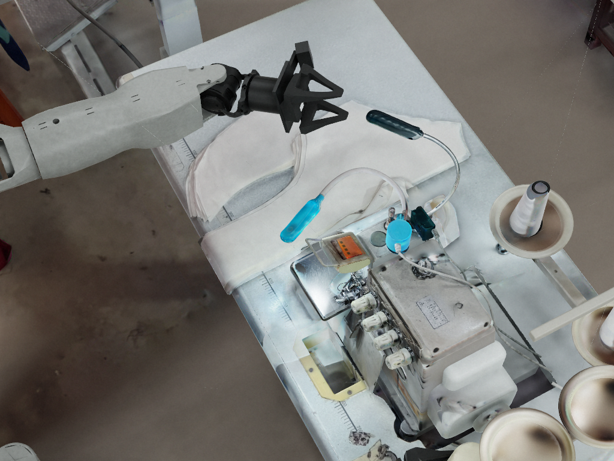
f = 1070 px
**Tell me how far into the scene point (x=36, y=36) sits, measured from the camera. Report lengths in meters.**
3.03

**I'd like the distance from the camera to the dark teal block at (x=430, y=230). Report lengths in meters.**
1.58

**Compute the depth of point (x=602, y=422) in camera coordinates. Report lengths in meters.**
1.47

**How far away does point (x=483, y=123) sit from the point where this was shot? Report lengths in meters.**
2.92

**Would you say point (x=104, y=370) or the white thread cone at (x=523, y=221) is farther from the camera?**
point (x=104, y=370)

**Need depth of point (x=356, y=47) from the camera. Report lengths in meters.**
2.08

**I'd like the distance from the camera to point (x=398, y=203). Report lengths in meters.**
1.77

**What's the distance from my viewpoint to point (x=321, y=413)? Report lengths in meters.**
1.70

